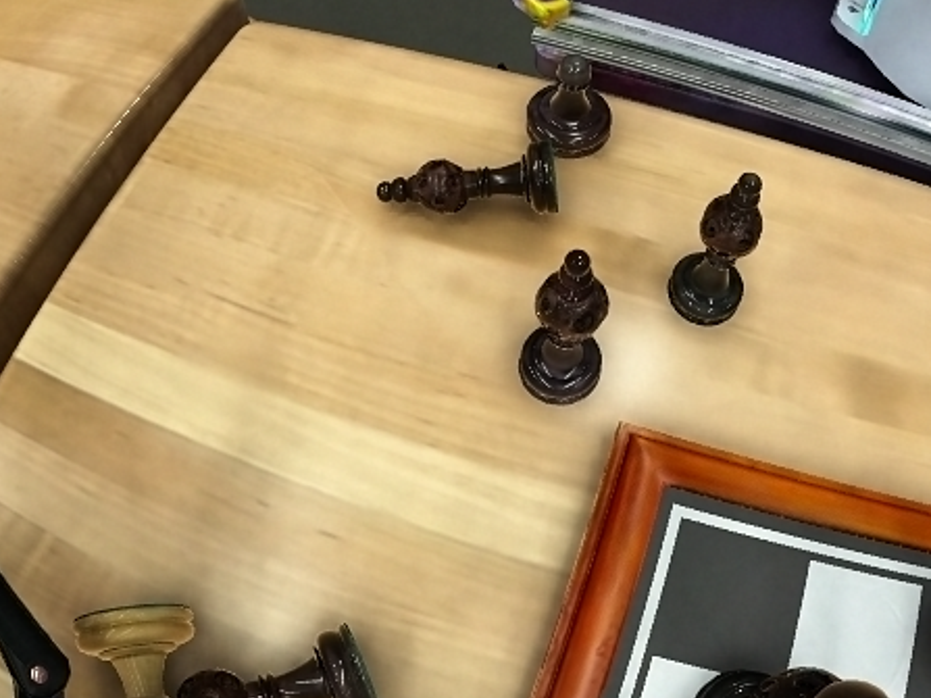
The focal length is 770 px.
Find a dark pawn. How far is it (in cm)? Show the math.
Position in the image: (575, 113)
Endpoints: (543, 87), (608, 138)
Apparent size = √((608 − 543)² + (138 − 87)²) = 83 px
Physical size ≈ 3.6 cm
Distance = focal length × physical size / apparent size = 770 × 3.6 / 83 = 33.4 cm
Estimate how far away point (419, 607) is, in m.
0.216
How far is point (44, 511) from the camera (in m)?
0.223
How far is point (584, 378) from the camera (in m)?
0.250
